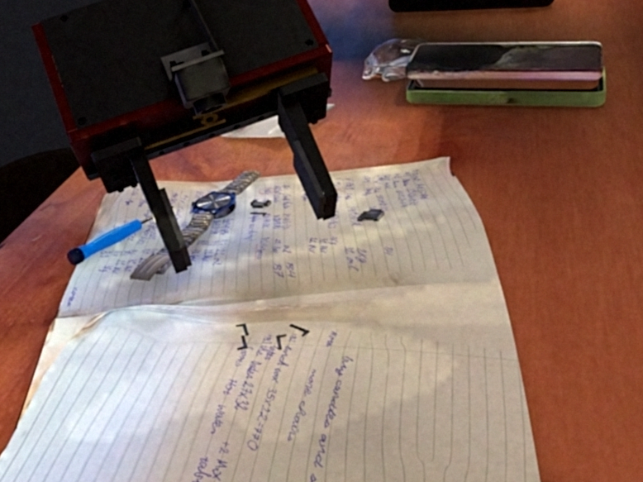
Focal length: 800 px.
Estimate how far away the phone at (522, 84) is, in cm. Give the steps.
Actual size ≈ 14.8 cm
Edges: (414, 84), (598, 84)
Size in pixels = 598 − 414 = 184 px
Distance from the camera = focal length × actual size ÷ size in pixels = 800 × 14.8 ÷ 184 = 64.3 cm
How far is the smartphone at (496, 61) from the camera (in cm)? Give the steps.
Actual size ≈ 15.9 cm
Edges: (409, 61), (603, 61)
Size in pixels = 603 − 409 = 194 px
Distance from the camera = focal length × actual size ÷ size in pixels = 800 × 15.9 ÷ 194 = 65.6 cm
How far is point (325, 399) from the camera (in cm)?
35.3
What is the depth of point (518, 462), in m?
0.31
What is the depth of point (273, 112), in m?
0.46
